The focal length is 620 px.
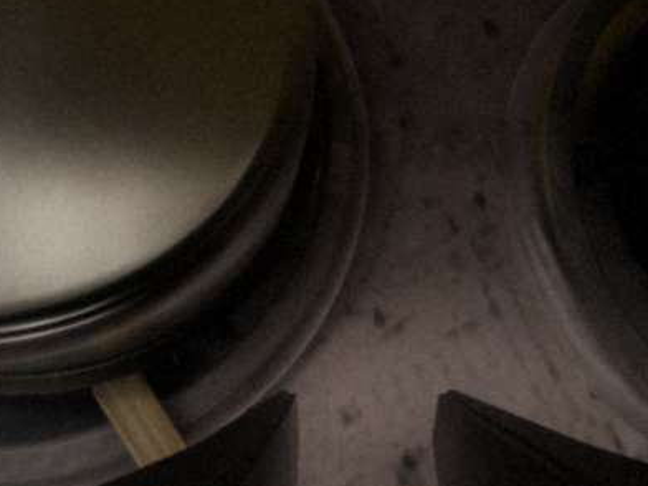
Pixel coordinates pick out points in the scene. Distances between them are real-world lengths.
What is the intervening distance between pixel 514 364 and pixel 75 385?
0.286ft

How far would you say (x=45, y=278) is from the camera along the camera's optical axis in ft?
0.248

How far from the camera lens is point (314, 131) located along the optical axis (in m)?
0.115

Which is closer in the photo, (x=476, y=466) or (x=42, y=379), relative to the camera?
(x=476, y=466)

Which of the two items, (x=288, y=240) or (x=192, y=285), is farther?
(x=288, y=240)

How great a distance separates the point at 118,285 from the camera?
0.077 metres

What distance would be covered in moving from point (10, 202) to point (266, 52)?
3.9 centimetres

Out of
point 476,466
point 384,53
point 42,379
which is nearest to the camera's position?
point 476,466

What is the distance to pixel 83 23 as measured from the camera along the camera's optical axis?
0.083m

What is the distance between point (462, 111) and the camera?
14.4 centimetres

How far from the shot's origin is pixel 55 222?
0.077 metres

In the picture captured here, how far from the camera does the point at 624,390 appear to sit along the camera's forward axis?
12.5 centimetres

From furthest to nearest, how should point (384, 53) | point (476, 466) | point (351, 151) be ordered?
point (384, 53) → point (351, 151) → point (476, 466)

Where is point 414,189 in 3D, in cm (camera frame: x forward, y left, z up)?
(13.8, -2.0, 1.2)

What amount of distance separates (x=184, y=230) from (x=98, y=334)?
0.017 m

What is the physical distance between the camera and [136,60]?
0.274 feet

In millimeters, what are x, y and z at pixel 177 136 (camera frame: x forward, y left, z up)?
(82, 19, 14)

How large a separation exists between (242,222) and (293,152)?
0.013 metres

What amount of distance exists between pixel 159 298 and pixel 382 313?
62 mm

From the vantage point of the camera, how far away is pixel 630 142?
127 mm

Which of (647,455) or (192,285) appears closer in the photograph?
(192,285)

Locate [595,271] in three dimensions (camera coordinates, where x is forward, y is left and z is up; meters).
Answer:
(0.125, -0.055, -0.006)
